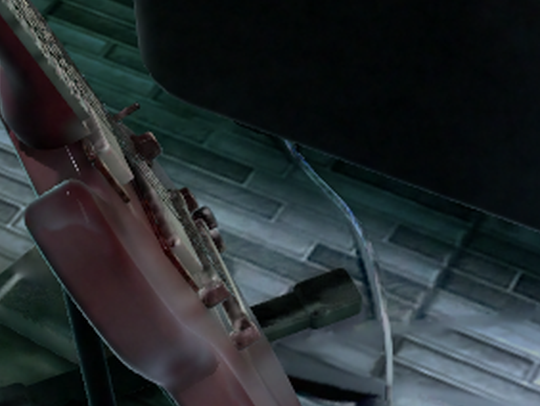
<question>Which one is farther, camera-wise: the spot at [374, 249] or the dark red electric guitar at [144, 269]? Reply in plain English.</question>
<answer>The spot at [374, 249] is farther.</answer>
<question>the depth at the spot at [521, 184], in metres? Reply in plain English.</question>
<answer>Depth: 1.42 meters.</answer>
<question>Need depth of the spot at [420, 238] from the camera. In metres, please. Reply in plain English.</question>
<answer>Looks like 1.57 meters.</answer>
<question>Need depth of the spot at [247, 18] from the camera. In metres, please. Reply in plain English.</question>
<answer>That's 1.44 meters.</answer>
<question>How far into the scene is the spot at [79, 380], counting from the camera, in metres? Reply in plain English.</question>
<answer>Looks like 1.48 meters.</answer>
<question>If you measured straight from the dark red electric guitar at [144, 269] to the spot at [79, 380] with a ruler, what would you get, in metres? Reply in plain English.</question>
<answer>Somewhere around 0.45 meters.</answer>
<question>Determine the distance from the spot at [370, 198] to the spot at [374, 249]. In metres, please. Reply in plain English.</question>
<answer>That's roughly 0.05 meters.</answer>
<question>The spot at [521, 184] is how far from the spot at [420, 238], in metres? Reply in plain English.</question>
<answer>Looks like 0.17 meters.</answer>
